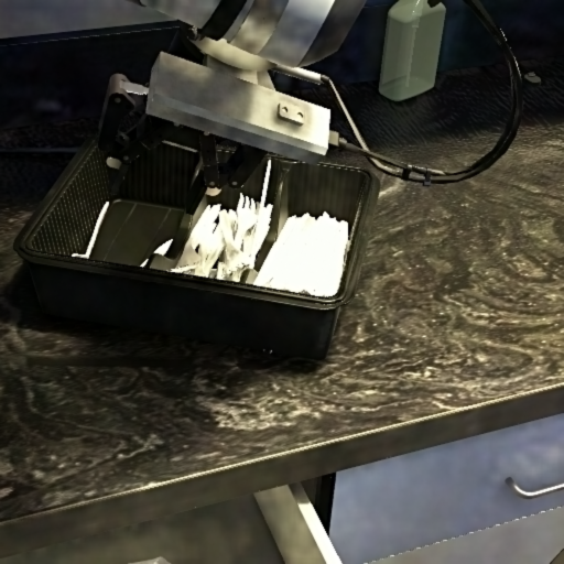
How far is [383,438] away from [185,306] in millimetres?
209

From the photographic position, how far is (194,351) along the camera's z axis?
0.933 metres

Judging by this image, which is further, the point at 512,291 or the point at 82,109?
the point at 82,109

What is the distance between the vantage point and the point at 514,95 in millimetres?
735

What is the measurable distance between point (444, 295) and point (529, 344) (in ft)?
0.323

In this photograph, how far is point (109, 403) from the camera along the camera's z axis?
0.876 metres

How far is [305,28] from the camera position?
63.2 centimetres

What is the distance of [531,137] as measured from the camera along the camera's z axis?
127.9cm

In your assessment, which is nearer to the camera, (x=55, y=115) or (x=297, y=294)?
(x=297, y=294)

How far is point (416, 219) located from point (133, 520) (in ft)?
1.556

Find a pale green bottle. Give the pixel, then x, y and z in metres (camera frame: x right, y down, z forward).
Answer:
(399, 79), at (0.149, -0.256, 1.311)

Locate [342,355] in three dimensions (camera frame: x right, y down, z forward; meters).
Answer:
(0.055, 0.067, 0.940)

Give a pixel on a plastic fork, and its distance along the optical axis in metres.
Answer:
[203, 253], 1.004 metres

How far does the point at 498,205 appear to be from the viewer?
1.152 m

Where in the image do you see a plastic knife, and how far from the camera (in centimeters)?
(291, 264), 97.5 centimeters

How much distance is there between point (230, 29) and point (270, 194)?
0.443 meters

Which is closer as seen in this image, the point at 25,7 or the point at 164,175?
the point at 164,175

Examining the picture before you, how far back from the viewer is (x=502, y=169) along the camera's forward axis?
1215mm

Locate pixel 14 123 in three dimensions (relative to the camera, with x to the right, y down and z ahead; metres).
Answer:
(-0.317, -0.187, 1.227)

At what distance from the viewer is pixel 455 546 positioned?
1041 mm
